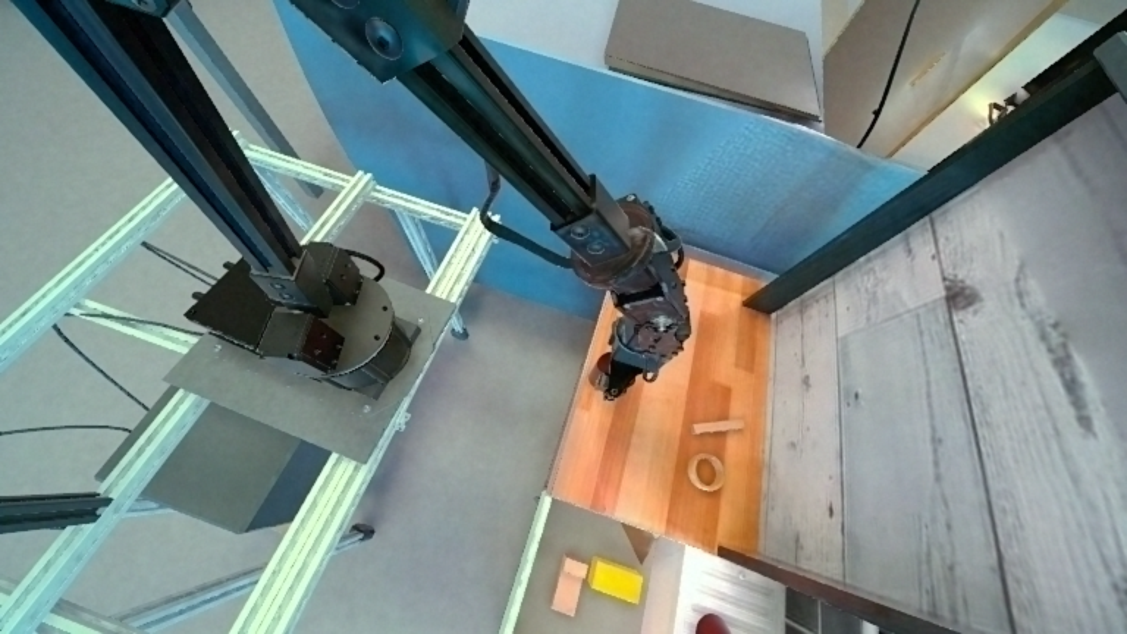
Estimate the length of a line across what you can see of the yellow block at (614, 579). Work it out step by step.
Physical span ≈ 6.4 cm
Opposite edges: (590, 571), (641, 588)
Span in pixels = √((641 − 590)² + (588 − 571)²) = 54 px
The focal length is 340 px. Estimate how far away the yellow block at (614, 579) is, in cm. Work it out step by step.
Depth = focal length × physical span ÷ span in pixels = 340 × 6.4 ÷ 54 = 40.3 cm
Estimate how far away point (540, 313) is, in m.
1.086
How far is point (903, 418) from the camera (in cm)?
28.3
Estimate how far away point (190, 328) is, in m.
0.963
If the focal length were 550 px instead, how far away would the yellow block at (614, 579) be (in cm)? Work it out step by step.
Depth = focal length × physical span ÷ span in pixels = 550 × 6.4 ÷ 54 = 65.2 cm
